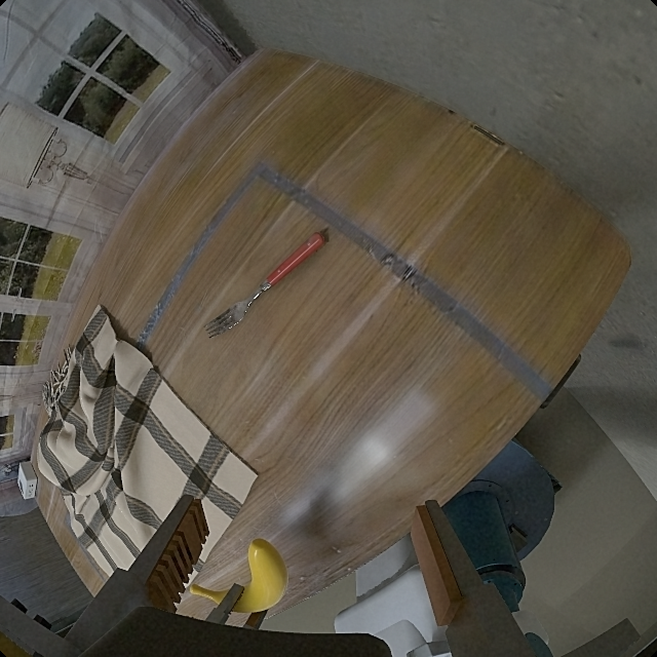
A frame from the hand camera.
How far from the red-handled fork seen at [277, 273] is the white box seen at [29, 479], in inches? 41.4 inches.
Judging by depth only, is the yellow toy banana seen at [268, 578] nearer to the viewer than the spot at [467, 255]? Yes.
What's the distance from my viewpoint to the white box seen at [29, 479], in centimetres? 59.4 centimetres.
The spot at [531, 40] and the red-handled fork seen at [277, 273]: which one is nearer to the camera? The spot at [531, 40].
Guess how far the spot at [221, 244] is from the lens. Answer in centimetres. 42.6 centimetres.
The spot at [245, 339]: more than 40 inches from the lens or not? No.
